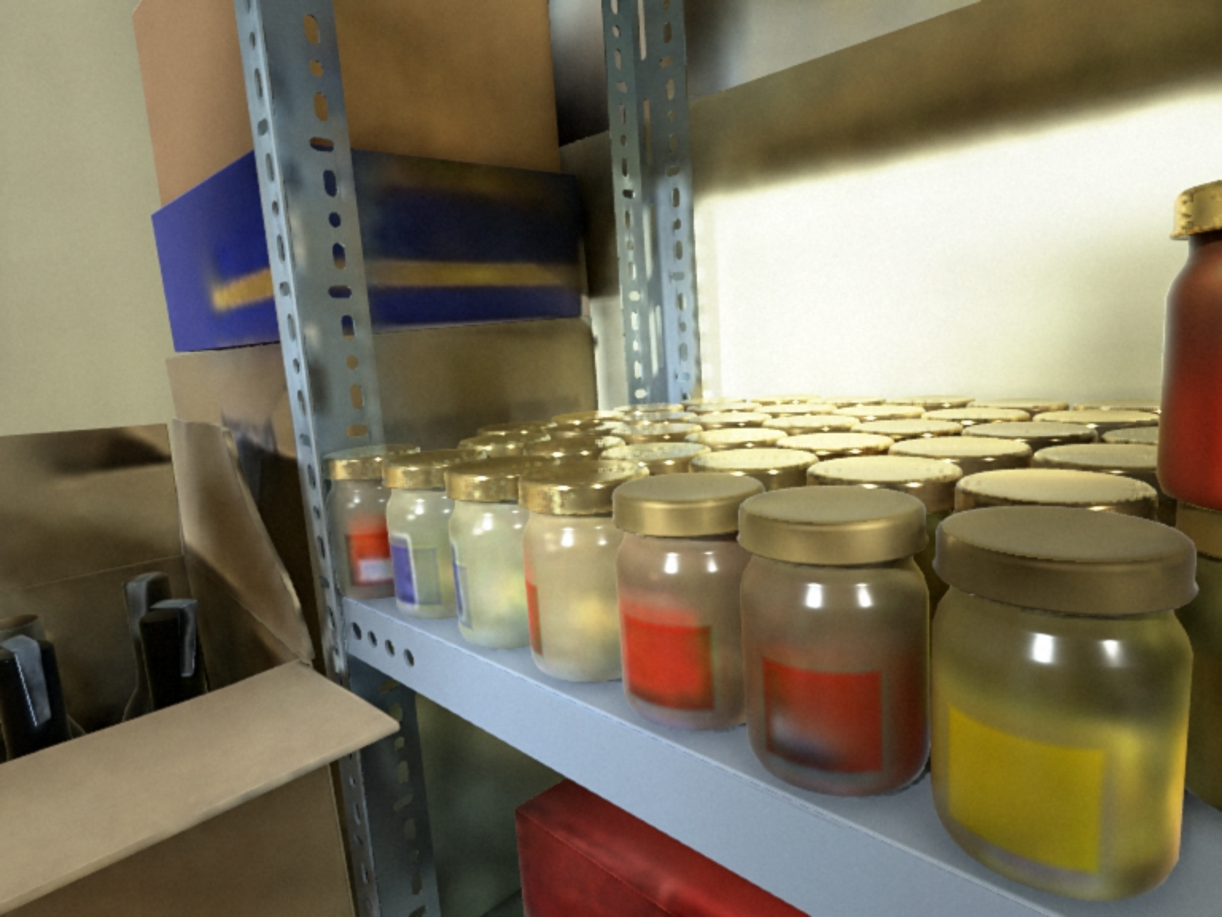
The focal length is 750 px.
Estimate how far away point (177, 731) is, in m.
0.318
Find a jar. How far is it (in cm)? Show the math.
Location: (832, 690)
Opposite edges: (743, 676), (929, 674)
Span in pixels = sqrt((929 - 743)^2 + (676 - 674)^2) = 186 px
Actual span: about 4.9 cm
Depth = focal length * actual span / span in pixels = 750 * 4.9 / 186 = 19.8 cm
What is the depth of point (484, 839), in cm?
65.3
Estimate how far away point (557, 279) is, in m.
0.660
